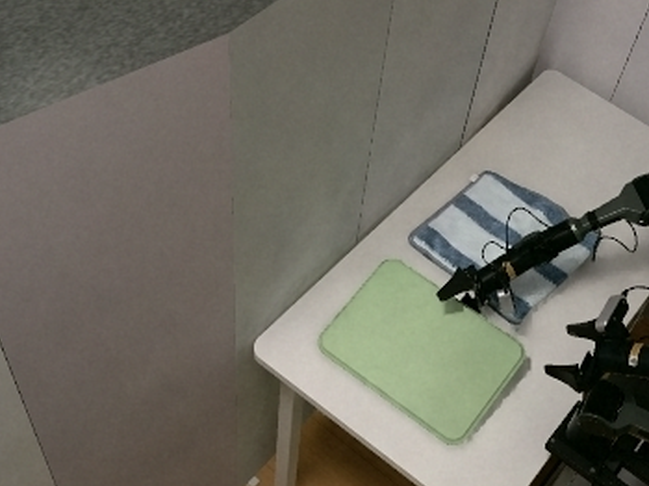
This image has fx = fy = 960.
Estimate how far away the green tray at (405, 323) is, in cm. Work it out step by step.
Real size ≈ 36.7 cm
Edges: (352, 297), (493, 400)
Size in the image = √((493 − 352)² + (400 − 297)²) = 175 px
Distance = focal length × real size / size in the image = 960 × 36.7 / 175 = 201.3 cm
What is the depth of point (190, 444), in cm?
210.1
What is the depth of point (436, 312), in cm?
201.6
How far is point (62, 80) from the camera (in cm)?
331.1
